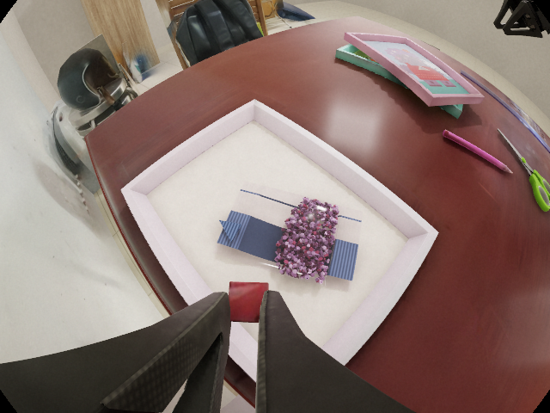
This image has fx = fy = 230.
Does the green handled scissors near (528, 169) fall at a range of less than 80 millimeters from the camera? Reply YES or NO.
NO

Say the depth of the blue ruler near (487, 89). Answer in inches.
10.1 inches

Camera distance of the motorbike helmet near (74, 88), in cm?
48.7 centimeters

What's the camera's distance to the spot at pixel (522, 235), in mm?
126 millimeters

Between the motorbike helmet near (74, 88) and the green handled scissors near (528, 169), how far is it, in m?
1.129 meters

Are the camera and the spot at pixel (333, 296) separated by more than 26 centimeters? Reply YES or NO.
NO

